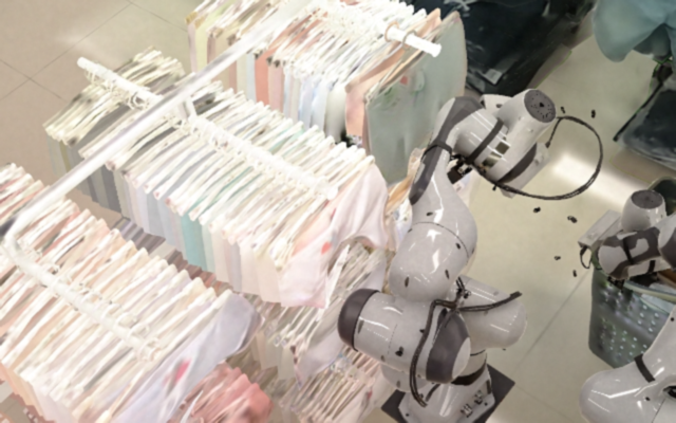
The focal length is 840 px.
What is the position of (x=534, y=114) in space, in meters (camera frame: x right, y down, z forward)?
(0.344, -0.169, 1.460)

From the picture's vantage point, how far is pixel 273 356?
1.747 metres

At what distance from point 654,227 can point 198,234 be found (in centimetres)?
90.8

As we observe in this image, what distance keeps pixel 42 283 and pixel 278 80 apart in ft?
2.075

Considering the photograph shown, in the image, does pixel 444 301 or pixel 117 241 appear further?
pixel 117 241

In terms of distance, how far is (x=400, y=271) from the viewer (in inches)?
50.29

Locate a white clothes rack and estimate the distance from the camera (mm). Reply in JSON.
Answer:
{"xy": [181, 93], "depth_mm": 1463}

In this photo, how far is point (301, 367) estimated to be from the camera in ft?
5.460

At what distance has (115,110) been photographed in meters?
1.674

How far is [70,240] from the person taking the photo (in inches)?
56.83

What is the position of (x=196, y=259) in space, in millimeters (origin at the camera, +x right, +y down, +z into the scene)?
(-261, 89, 1544)

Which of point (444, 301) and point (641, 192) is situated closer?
point (444, 301)

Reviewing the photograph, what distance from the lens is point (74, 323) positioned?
1326 millimetres

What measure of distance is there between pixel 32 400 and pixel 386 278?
985 mm

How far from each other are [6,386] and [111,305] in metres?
0.379

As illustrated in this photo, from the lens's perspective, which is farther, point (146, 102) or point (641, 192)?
point (641, 192)

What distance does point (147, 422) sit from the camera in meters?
1.314

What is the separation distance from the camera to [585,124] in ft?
5.417
